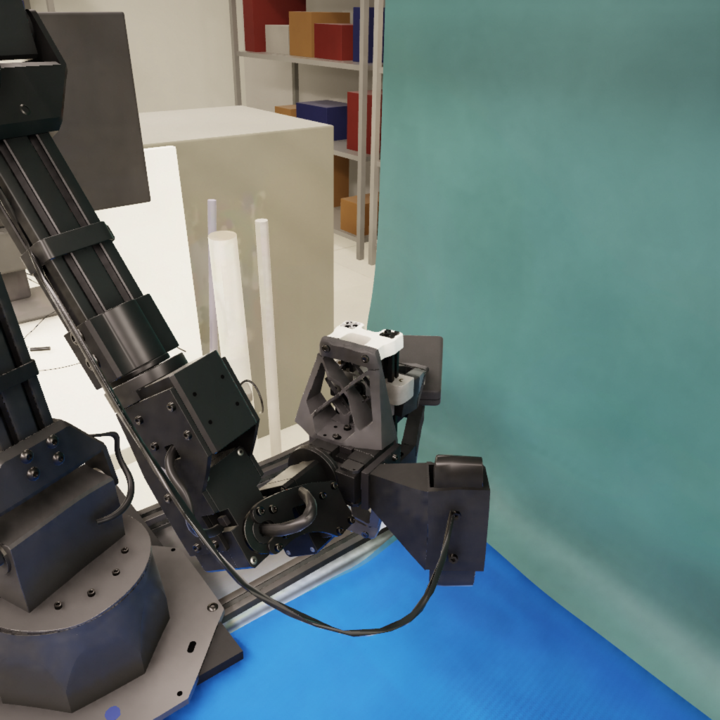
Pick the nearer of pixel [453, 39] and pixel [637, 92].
pixel [637, 92]
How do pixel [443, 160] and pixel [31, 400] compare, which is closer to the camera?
pixel [31, 400]
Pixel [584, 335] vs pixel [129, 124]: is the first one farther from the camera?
no
